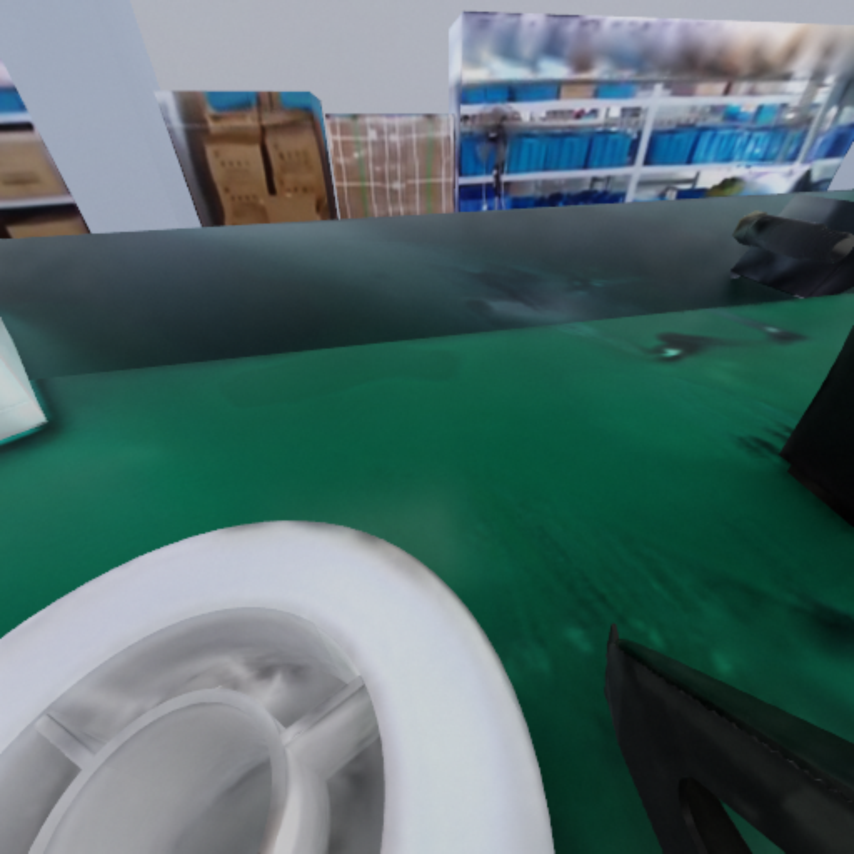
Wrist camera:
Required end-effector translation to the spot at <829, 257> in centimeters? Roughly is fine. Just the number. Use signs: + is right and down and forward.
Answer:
33, -15, 25
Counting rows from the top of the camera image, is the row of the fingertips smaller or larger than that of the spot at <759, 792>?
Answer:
smaller
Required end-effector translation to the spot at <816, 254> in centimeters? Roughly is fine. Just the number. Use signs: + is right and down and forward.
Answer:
32, -15, 25
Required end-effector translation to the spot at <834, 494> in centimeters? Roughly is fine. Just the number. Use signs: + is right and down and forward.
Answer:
15, -2, 6
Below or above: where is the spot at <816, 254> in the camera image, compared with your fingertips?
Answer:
above
